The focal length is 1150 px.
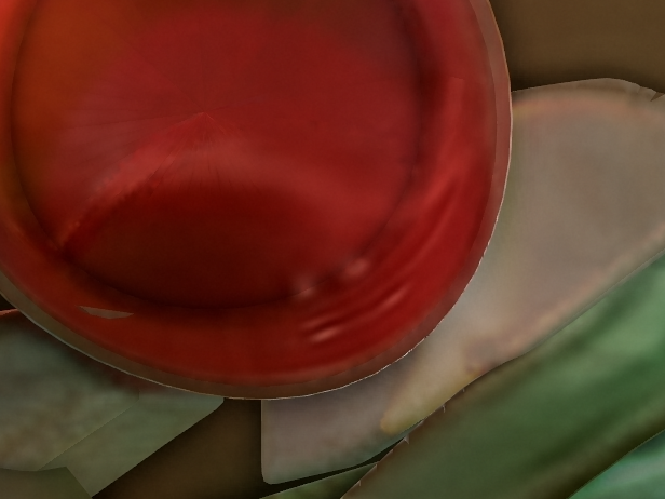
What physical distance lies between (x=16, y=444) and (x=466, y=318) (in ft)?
0.16

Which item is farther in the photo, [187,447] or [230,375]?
[187,447]

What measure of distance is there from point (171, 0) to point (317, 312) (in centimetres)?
3.5

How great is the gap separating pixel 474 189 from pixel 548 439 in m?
0.03

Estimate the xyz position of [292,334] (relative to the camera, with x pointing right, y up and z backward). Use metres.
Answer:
(-0.004, -0.008, -0.115)

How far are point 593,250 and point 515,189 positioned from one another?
1.0 cm

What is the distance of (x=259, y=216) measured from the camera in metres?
0.12

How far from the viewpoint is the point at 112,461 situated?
0.371 ft

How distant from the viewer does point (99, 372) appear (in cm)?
10.5

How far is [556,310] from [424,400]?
0.055ft

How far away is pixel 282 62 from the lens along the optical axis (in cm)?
11.5

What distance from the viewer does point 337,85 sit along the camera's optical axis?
4.56 inches

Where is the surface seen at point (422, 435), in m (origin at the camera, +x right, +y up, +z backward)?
(0.009, -0.019, -0.119)

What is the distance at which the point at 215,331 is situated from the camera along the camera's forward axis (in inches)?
4.64

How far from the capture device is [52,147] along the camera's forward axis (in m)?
0.11

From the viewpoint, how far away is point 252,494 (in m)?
0.13

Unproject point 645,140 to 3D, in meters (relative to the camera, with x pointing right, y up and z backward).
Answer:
(0.032, 0.011, -0.121)

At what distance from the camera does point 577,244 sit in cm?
12.1

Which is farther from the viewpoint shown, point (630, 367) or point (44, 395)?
point (630, 367)

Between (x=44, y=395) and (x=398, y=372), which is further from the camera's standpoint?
(x=398, y=372)

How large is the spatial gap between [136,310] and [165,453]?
0.74 inches
